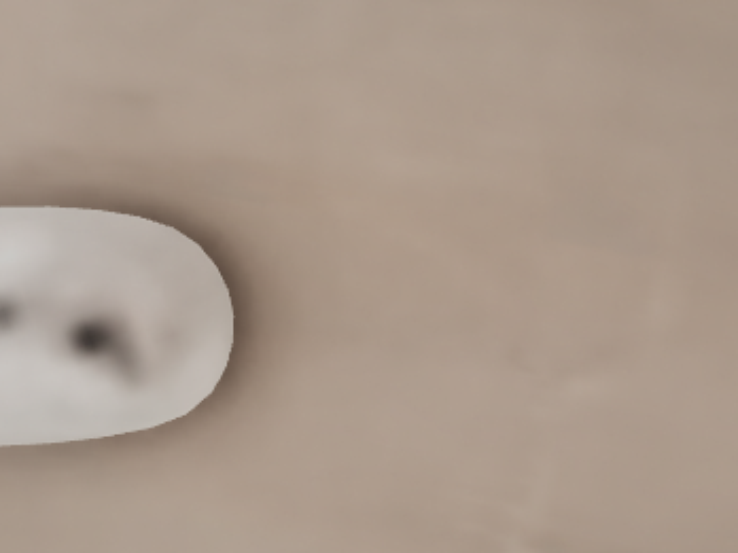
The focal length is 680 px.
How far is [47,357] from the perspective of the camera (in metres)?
0.153

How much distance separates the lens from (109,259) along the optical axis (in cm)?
15.6

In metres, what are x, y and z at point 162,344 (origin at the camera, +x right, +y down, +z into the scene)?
(-0.054, 0.017, 0.160)

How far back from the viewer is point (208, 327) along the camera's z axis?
169 millimetres

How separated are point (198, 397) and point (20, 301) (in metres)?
0.050

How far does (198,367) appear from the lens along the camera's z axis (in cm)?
16.8

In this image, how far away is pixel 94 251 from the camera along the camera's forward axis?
15.5 cm

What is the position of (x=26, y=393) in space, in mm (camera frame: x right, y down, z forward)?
(-85, 28, 153)

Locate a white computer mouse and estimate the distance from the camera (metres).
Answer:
(151, 297), 0.158 metres

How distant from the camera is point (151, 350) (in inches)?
6.25

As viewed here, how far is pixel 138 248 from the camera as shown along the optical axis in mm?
160

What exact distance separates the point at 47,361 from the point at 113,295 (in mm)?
22

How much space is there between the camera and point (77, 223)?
0.161 metres

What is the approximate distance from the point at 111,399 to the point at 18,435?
0.026 metres

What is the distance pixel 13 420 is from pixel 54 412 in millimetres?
10
